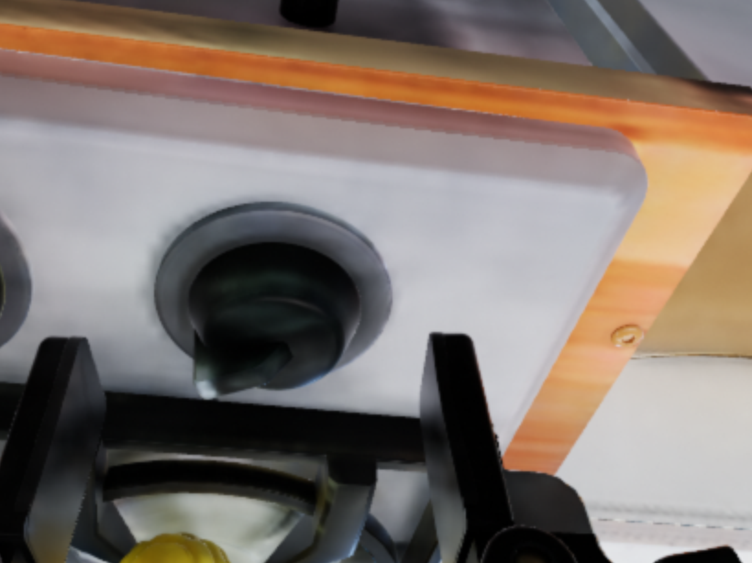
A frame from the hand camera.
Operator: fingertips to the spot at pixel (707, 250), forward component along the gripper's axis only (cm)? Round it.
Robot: 12 cm more.
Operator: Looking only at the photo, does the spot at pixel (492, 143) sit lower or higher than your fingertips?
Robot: In the photo, the spot at pixel (492, 143) appears higher than the fingertips.
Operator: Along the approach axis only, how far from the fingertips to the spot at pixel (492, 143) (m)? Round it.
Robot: Estimated 0.02 m.
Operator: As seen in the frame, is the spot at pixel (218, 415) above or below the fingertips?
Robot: The spot at pixel (218, 415) appears below the fingertips in the frame.
